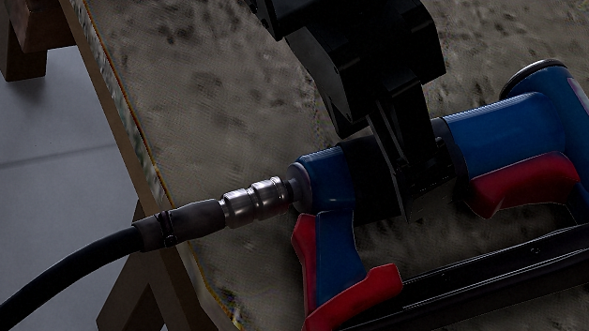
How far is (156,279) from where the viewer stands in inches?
70.00

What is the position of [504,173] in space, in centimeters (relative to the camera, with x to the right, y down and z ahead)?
(11.3, 0.4, 112.4)

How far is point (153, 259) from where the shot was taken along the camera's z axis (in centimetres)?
177.5

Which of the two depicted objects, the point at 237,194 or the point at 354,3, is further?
the point at 237,194

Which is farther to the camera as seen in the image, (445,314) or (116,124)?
(116,124)

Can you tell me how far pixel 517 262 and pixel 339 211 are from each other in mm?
98

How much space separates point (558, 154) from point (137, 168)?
243 millimetres

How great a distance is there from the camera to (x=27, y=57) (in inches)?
86.63

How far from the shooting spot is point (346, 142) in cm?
111.4

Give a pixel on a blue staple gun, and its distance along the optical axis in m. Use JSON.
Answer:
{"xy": [558, 143], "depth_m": 1.137}

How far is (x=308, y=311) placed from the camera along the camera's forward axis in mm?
1056

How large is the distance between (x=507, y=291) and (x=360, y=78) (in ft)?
0.500

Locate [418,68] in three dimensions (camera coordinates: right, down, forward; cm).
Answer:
(6.2, -4.8, 102.8)

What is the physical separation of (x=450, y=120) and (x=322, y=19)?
0.521 feet

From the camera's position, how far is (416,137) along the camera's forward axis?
3.389ft

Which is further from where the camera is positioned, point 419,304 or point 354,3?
point 419,304

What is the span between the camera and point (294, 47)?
41.97 inches

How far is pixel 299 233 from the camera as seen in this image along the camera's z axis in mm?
1082
